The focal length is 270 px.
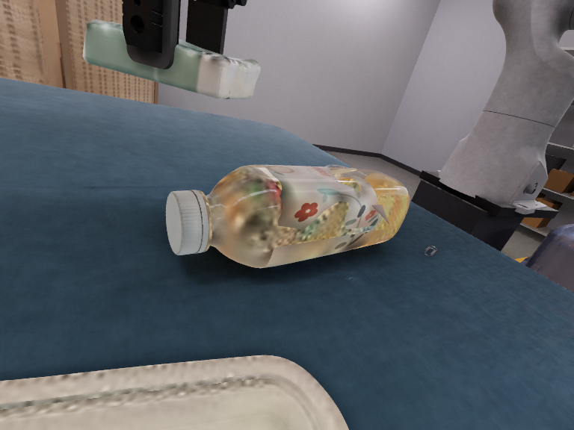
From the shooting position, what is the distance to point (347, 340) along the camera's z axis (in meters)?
0.14

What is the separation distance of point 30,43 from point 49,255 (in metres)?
0.74

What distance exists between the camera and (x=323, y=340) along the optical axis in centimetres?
14.0

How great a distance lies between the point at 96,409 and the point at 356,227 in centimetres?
16.4

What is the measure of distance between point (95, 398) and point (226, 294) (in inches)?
2.78

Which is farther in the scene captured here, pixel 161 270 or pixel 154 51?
pixel 161 270

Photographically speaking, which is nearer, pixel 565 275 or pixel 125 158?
pixel 125 158

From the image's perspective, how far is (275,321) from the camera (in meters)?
0.14

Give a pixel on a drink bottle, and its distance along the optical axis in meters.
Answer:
[252,229], 0.149 meters

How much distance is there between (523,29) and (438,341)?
1.739ft

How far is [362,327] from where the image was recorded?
0.507 ft

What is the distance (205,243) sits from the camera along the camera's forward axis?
0.479 feet

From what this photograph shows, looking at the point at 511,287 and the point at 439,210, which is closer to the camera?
the point at 511,287

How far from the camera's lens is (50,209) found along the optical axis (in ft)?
0.60

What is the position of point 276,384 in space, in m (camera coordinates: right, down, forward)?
(-0.004, 0.068, 0.108)

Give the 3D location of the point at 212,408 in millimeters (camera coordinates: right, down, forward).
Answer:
(-27, 69, 97)

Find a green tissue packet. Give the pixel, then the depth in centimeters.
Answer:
(206, 78), 12.8 centimeters

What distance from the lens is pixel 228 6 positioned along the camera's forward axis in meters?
0.16

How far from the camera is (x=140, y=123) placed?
0.43 m
